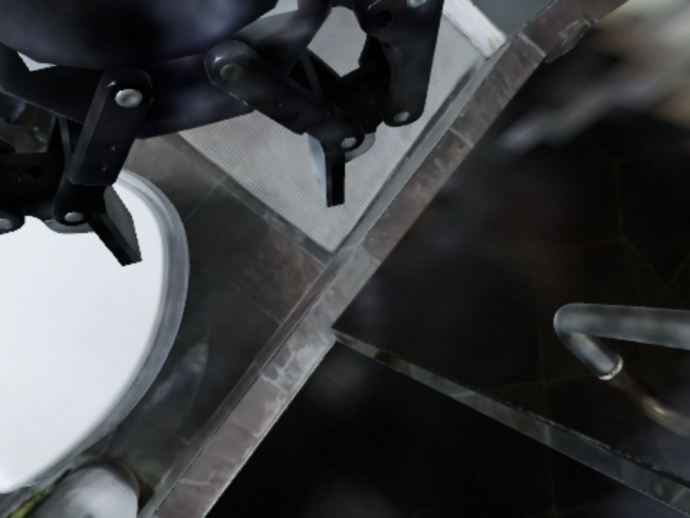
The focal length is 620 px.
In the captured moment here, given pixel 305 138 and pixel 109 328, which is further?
pixel 305 138

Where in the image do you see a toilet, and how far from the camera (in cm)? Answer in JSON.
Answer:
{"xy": [170, 230], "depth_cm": 93.8}

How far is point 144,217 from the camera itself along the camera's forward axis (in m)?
0.904

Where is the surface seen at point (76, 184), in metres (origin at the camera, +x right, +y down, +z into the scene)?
(-0.076, -0.021, 0.179)

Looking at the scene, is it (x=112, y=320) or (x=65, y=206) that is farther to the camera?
(x=112, y=320)

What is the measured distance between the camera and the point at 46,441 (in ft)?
2.833

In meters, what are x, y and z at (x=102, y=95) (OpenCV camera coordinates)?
(-0.057, -0.039, 0.149)

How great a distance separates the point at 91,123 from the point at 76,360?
800mm

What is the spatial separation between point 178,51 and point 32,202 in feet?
0.320

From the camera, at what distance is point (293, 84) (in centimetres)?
16.9

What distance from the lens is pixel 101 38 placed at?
0.111m

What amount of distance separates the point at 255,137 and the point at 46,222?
3.825 feet

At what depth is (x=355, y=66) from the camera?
1.386m

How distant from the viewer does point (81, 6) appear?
0.344 feet

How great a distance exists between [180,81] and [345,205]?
1215 millimetres

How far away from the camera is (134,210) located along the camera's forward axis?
2.957 feet

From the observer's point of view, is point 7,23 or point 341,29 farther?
point 341,29

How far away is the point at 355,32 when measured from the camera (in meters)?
1.388
